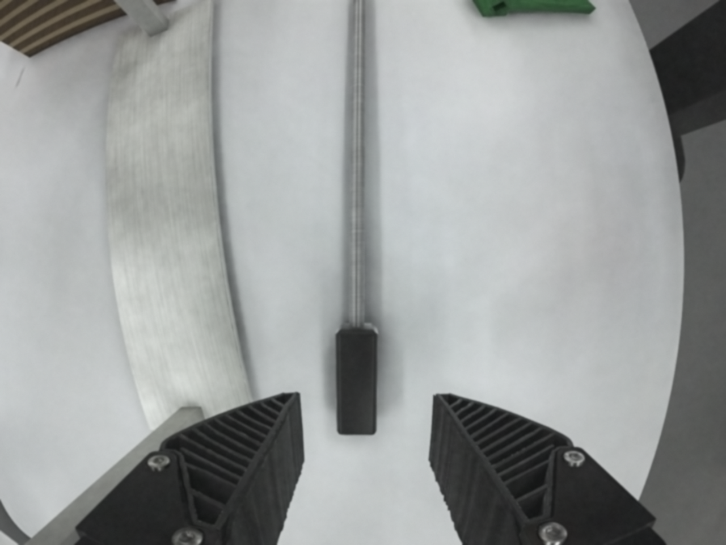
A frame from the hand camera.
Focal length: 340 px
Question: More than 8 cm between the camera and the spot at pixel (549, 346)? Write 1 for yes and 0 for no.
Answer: 1

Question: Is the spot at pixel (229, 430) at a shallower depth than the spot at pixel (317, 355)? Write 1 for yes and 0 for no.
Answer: 1

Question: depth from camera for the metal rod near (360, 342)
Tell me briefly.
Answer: It's roughly 12.8 cm from the lens.

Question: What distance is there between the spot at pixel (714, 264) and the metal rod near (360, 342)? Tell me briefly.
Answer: Estimated: 168.7 cm.

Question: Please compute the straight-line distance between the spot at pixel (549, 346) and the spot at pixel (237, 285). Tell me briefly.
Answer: It's about 14.9 cm.

